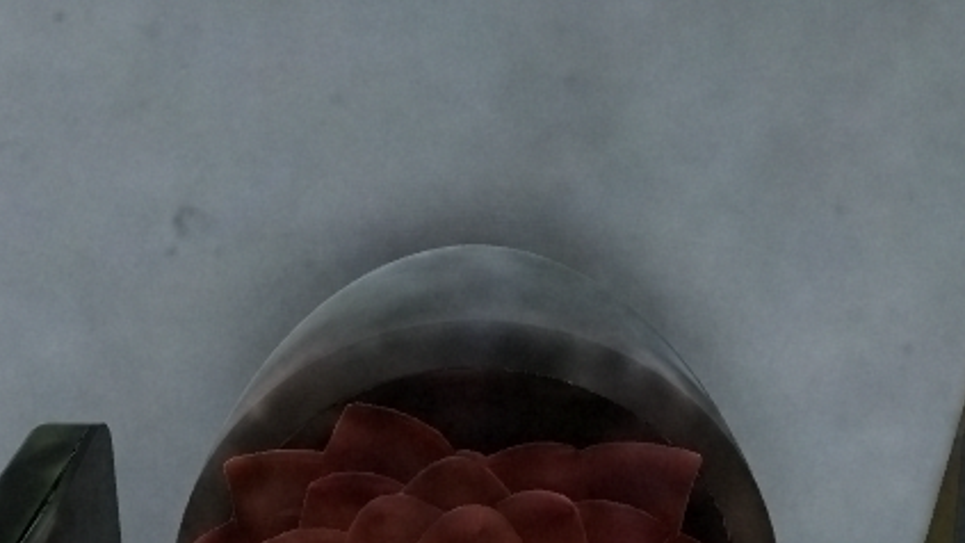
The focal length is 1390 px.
- L/R offset from the fingertips to the spot at pixel (847, 459): 4.5 cm right
- forward fingertip travel left to the spot at pixel (847, 459): 3.3 cm
- Fingers up or down in cam image for the spot at pixel (847, 459): Down
